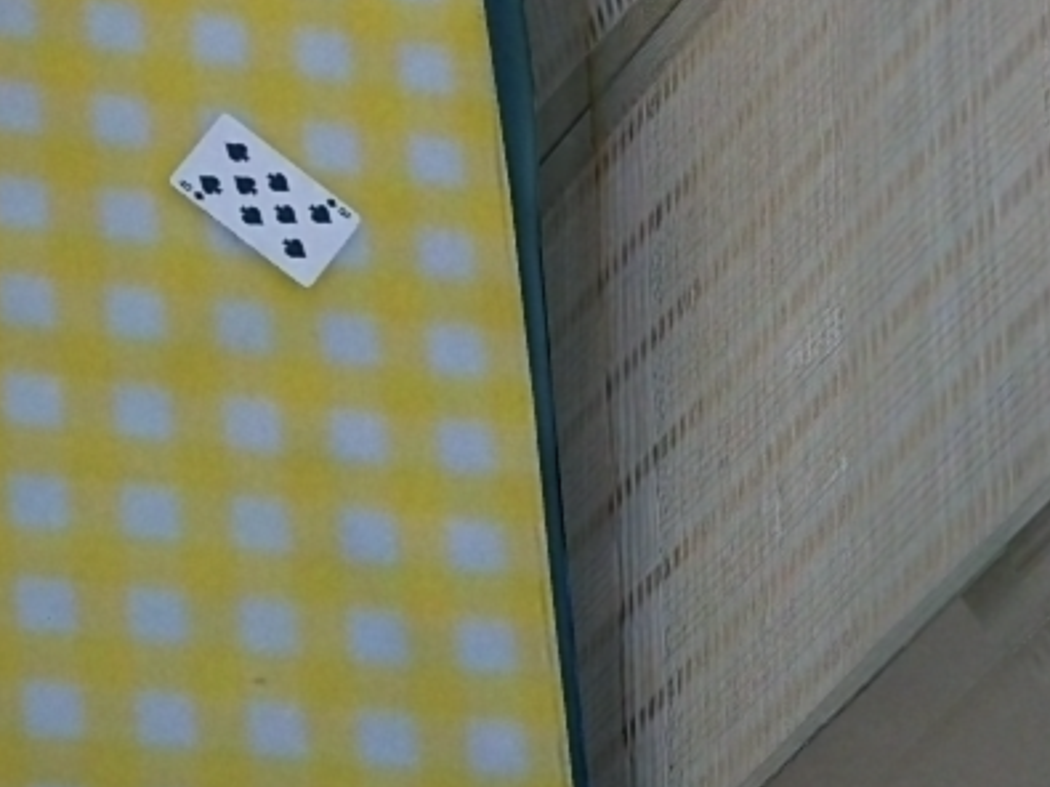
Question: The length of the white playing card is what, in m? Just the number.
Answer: 0.09

